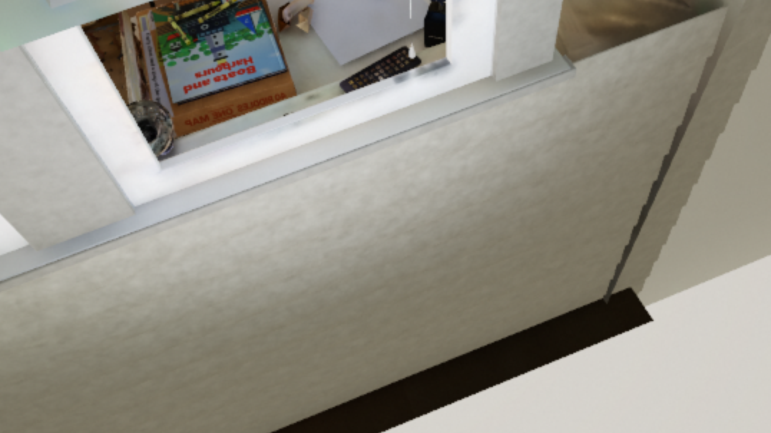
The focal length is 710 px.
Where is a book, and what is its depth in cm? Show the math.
Location: (238, 36)
Opposite edges: (163, 58), (270, 25)
Size in the image = √((270 - 163)² + (58 - 25)²) = 112 px
True size ≈ 20.2 cm
Distance from the camera = focal length · true size / size in the image = 710 · 20.2 / 112 = 128.1 cm
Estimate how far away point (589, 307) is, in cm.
211.7
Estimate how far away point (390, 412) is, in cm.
201.2
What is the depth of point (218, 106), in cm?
122.5
